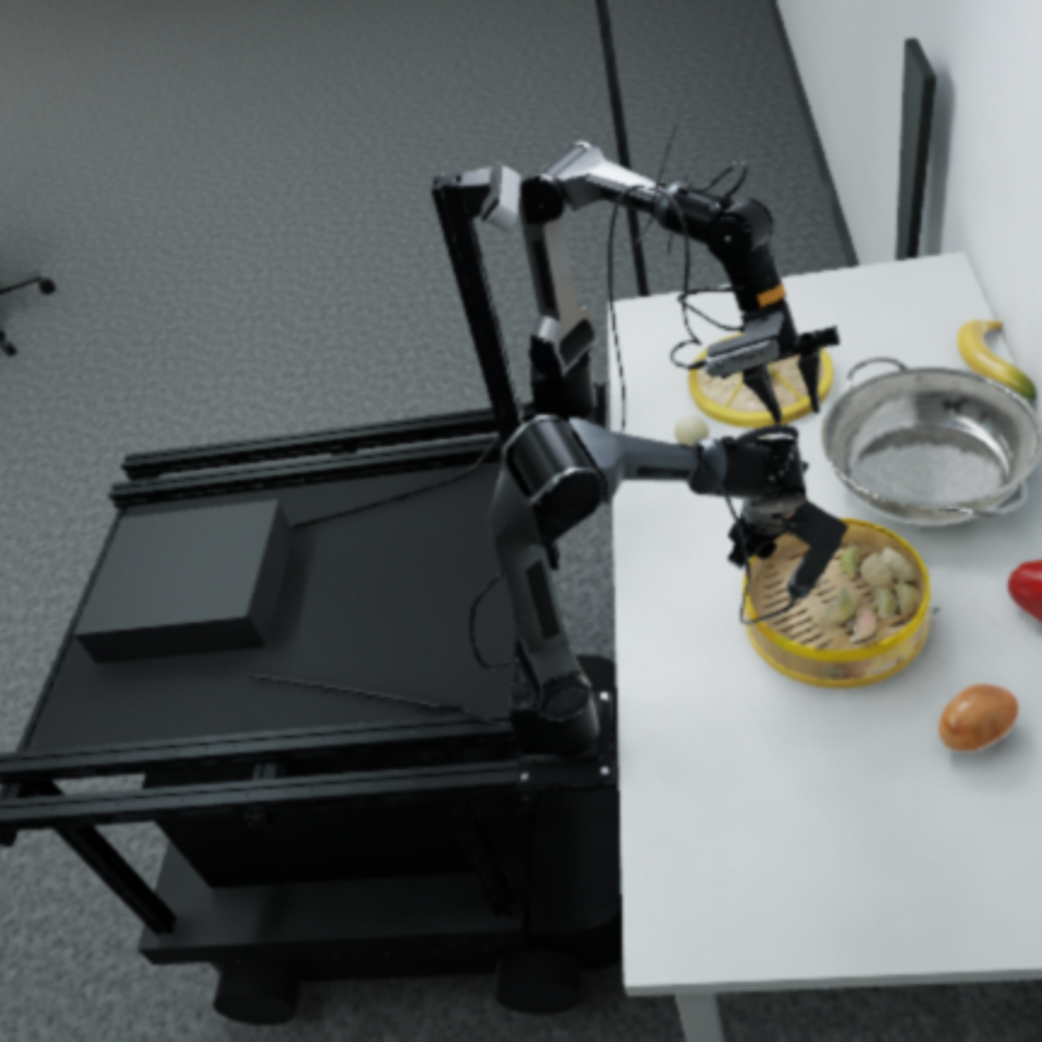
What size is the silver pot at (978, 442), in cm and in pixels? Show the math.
True size ~ 27.3 cm
Opposite edges: (823, 427), (1037, 463)
Apparent size = sqrt((1037 - 823)**2 + (463 - 427)**2) = 217 px
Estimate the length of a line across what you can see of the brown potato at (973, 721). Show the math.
True size ~ 8.9 cm
Opposite edges: (947, 747), (1005, 690)
Apparent size = sqrt((1005 - 947)**2 + (747 - 690)**2) = 81 px
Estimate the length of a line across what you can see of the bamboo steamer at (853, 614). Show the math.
True size ~ 21.9 cm
Opposite edges: (796, 679), (914, 547)
Apparent size = sqrt((914 - 796)**2 + (679 - 547)**2) = 177 px
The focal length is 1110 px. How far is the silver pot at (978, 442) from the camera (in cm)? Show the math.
Distance from the camera = focal length * true size / apparent size = 1110 * 27.3 / 217 = 139.6 cm
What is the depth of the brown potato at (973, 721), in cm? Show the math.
Distance from the camera = focal length * true size / apparent size = 1110 * 8.9 / 81 = 122.0 cm
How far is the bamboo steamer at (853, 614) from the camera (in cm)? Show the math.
Distance from the camera = focal length * true size / apparent size = 1110 * 21.9 / 177 = 137.3 cm
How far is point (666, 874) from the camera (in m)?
1.188
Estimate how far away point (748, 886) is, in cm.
116.1
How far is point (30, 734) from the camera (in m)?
1.538
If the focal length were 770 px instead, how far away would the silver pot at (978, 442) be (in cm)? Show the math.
Distance from the camera = focal length * true size / apparent size = 770 * 27.3 / 217 = 96.9 cm
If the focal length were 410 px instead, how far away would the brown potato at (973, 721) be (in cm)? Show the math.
Distance from the camera = focal length * true size / apparent size = 410 * 8.9 / 81 = 45.0 cm
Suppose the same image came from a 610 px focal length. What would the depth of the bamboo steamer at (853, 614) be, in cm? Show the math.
Distance from the camera = focal length * true size / apparent size = 610 * 21.9 / 177 = 75.5 cm
